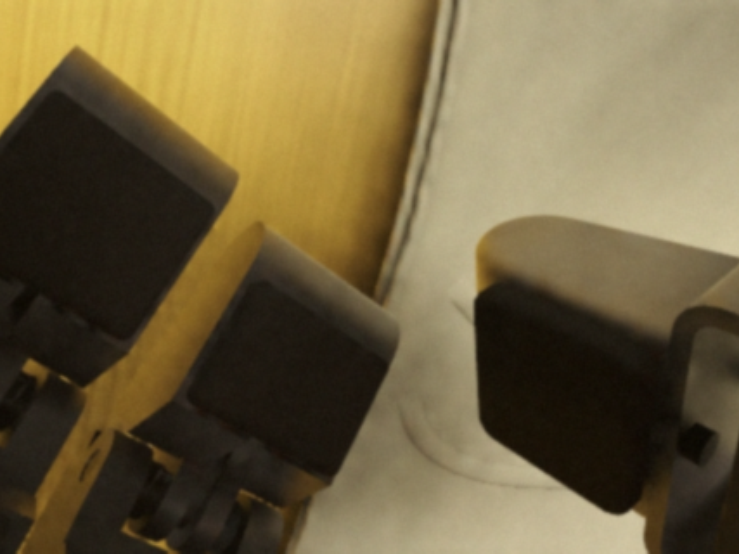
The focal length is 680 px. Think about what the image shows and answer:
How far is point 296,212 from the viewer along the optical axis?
0.203 metres

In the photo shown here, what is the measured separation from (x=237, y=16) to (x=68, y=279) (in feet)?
0.465

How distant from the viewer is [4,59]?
0.193 m

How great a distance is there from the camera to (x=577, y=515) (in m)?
0.223

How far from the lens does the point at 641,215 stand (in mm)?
196

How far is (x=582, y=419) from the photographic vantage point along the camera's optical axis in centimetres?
6.9

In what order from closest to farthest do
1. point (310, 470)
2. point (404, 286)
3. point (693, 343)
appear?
point (693, 343) < point (310, 470) < point (404, 286)

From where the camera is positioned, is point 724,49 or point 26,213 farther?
point 724,49

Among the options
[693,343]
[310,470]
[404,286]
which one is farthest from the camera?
[404,286]

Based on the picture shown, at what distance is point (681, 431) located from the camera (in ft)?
0.211

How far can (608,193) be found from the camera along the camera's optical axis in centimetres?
19.5

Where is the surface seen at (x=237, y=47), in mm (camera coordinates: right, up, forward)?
(-37, 65, 191)

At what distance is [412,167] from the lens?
6.55 inches

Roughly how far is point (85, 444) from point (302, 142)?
0.130 m

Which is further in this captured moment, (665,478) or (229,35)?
(229,35)

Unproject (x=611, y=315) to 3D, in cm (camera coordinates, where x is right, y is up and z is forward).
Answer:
(2.3, -0.4, 6.5)

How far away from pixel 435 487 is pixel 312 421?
0.153 meters

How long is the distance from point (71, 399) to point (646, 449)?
6.2cm

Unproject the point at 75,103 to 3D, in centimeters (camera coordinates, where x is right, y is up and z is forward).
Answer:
(-3.0, 1.8, 6.9)

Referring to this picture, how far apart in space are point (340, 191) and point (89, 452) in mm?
132

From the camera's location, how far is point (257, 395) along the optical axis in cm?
7.4

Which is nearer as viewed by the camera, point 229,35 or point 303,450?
point 303,450
